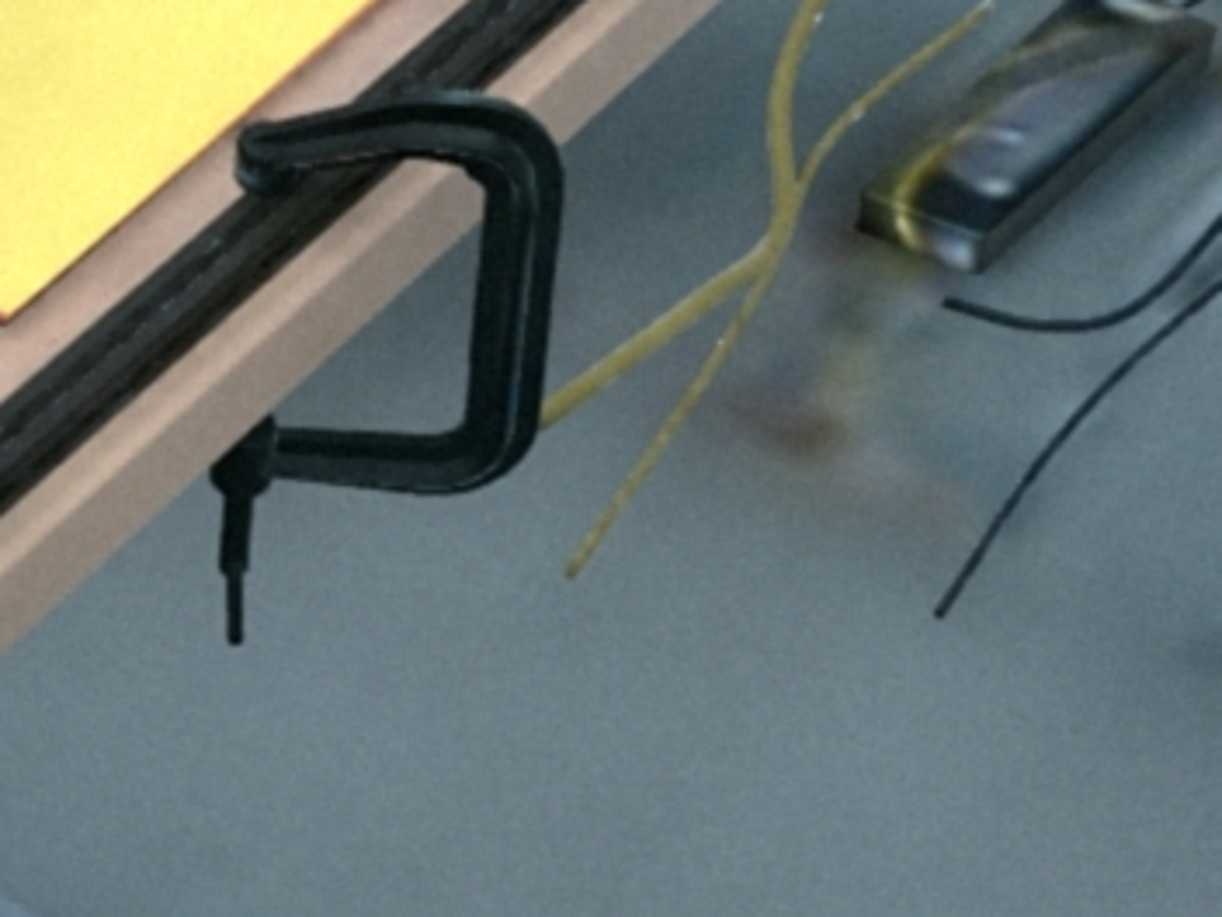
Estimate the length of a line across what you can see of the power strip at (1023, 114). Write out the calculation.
Real size ≈ 8.1 cm
Edge pixels: (986, 74), (1084, 180)
Apparent size = √((1084 - 986)² + (180 - 74)²) = 144 px
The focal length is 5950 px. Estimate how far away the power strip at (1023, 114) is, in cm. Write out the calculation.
Distance from the camera = focal length · real size / apparent size = 5950 · 8.1 / 144 = 334.7 cm
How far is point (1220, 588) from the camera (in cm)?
297.2
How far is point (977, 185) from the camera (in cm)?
314.4
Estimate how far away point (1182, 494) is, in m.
3.02
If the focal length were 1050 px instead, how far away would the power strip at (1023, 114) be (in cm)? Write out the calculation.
Distance from the camera = focal length · real size / apparent size = 1050 · 8.1 / 144 = 59.1 cm
